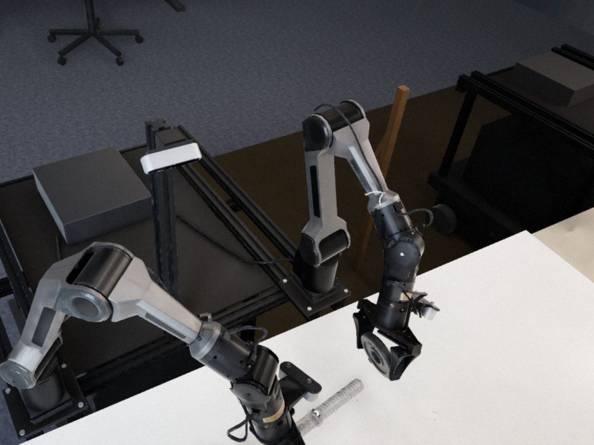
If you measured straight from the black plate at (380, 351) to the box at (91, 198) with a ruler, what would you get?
0.81 m
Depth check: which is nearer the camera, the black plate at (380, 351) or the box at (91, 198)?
The black plate
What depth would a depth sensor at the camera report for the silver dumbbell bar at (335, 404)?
0.97 m
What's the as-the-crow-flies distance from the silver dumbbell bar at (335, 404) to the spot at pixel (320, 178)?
0.41 m
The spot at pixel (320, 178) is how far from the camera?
1.04 m
